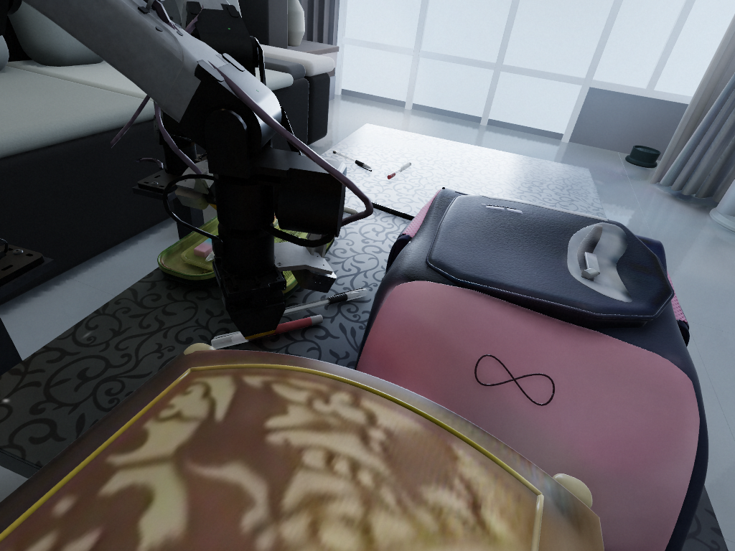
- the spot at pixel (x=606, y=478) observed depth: 31.2 cm
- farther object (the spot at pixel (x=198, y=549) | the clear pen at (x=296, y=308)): the clear pen at (x=296, y=308)
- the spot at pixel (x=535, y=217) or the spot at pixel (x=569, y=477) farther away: the spot at pixel (x=535, y=217)
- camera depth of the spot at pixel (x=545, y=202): 101.4 cm
